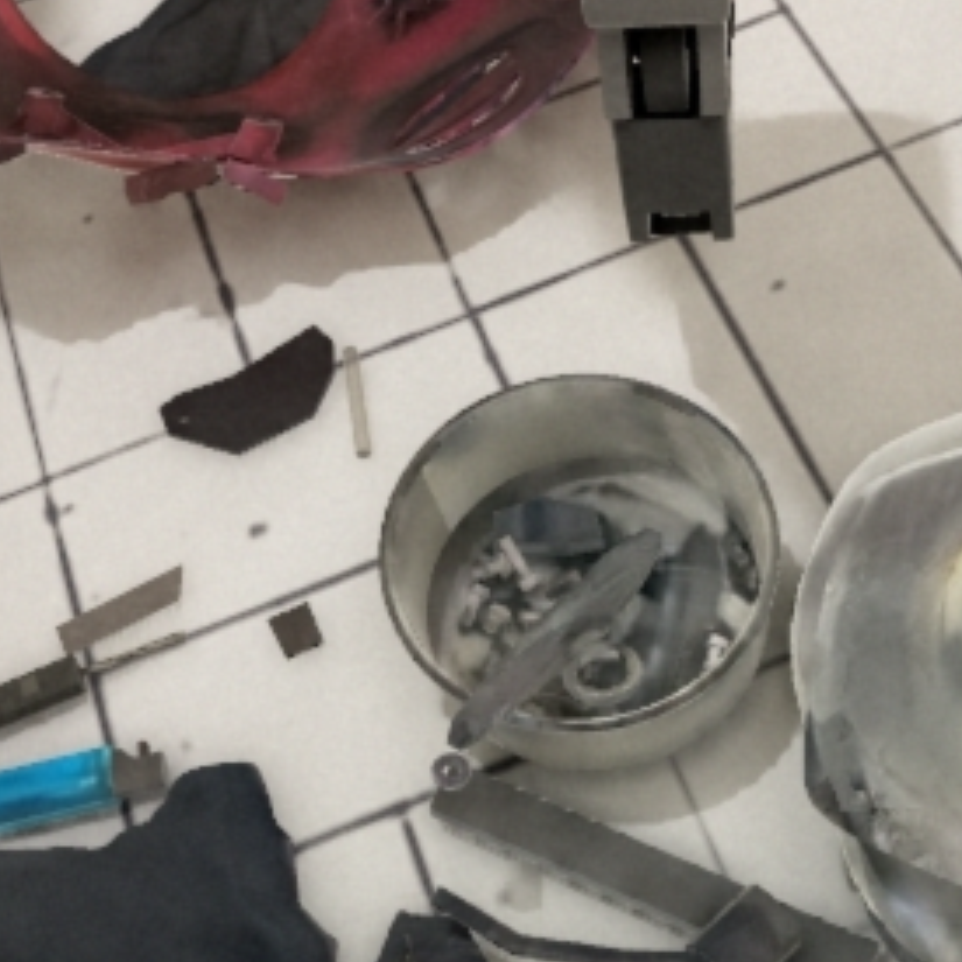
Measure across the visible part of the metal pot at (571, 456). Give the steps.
Real size ≈ 14.5 cm
Edge pixels: (378, 571), (779, 571)
Size in pixels = 779 - 378 = 401 px
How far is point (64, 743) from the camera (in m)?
0.681
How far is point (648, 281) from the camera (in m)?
0.760
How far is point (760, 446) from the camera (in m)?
0.706
